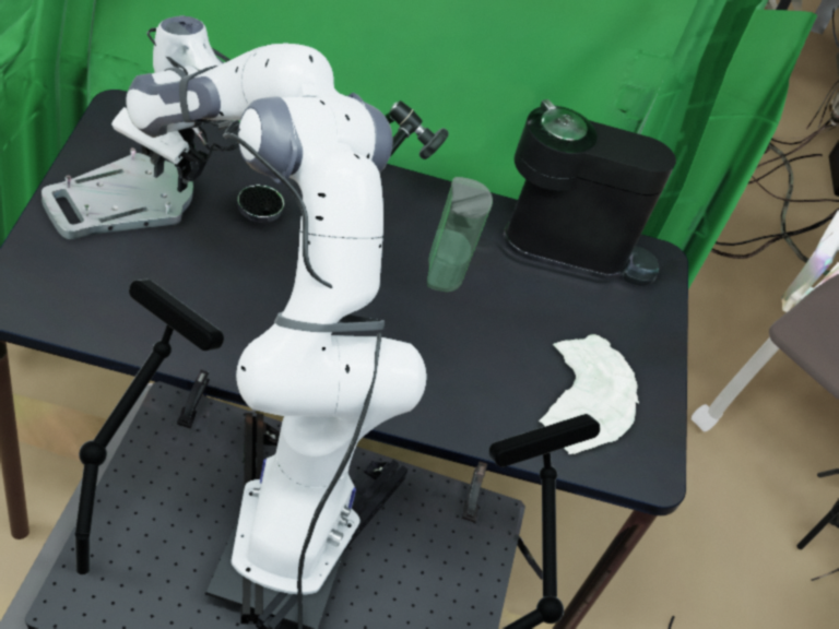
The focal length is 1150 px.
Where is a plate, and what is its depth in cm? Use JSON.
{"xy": [142, 203], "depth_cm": 218.6}
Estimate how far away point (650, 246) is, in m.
2.448
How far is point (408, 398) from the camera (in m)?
1.545
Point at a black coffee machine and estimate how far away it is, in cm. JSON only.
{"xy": [594, 229], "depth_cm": 226.2}
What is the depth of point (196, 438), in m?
1.884
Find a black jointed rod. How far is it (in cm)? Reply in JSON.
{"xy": [432, 143], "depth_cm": 219.6}
